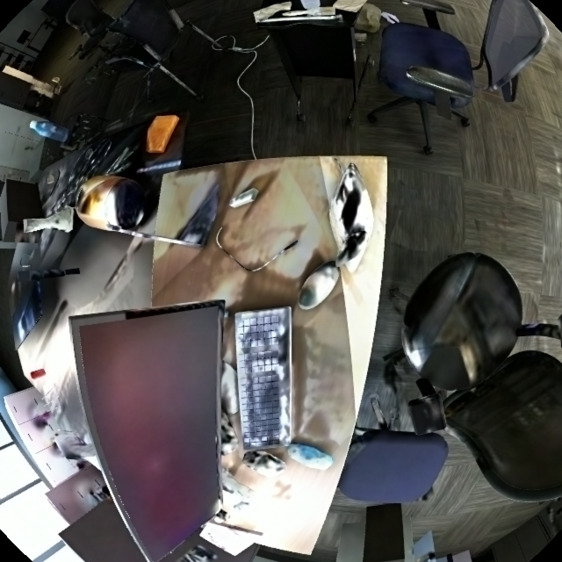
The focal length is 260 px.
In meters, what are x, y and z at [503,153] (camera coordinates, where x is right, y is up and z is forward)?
(1.346, 0.773, 1.011)

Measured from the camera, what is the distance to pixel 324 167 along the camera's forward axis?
62.1cm

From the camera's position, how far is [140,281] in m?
1.013

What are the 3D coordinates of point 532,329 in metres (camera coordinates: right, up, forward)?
(0.909, -0.176, 0.605)

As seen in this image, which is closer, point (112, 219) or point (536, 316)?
point (112, 219)

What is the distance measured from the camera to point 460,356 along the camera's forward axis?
0.739 m

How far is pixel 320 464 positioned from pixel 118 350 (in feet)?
2.069

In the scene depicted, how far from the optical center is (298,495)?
0.691m

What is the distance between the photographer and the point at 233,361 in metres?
0.721

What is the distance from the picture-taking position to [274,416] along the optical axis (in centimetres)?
67.0

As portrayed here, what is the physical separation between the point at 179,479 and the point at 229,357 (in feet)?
1.270

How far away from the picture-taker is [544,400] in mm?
455

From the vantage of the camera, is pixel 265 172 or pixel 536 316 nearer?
pixel 265 172

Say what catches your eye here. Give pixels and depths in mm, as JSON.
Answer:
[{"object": "dark triangular slab", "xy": [191, 235], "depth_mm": 735}, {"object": "side chair", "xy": [153, 27], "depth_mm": 907}, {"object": "office chair", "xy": [431, 77], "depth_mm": 604}, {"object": "screen", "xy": [160, 493], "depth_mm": 431}, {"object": "keyboard", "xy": [269, 370], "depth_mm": 666}, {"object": "dark blue seat", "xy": [387, 450], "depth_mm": 854}]

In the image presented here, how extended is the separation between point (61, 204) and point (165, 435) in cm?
161.6

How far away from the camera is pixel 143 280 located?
1008 millimetres

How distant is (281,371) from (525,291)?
1488mm

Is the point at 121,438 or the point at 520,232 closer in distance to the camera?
the point at 121,438
